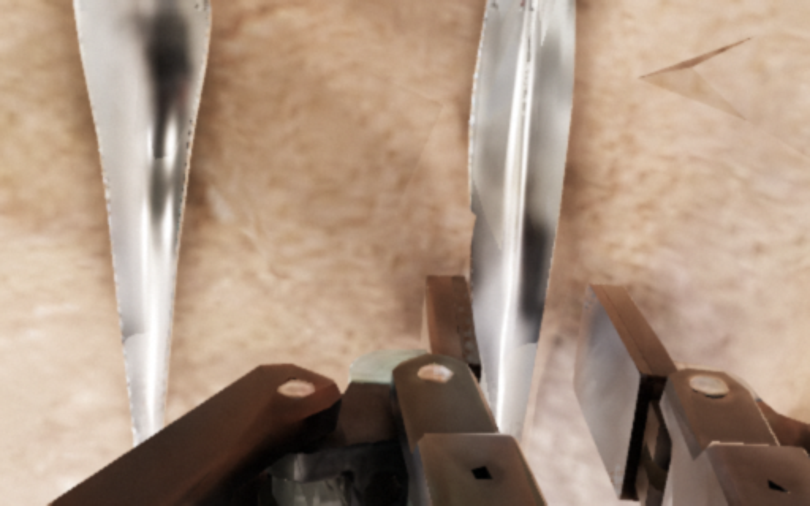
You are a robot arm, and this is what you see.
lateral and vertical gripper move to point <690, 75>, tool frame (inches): right: 1.2 / up: 1.8
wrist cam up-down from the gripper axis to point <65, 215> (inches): up: 0.8
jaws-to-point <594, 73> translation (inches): right: 0.5 / up: 1.8 / forward: 0.5
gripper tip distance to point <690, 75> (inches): 2.2
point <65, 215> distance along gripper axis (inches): 0.2
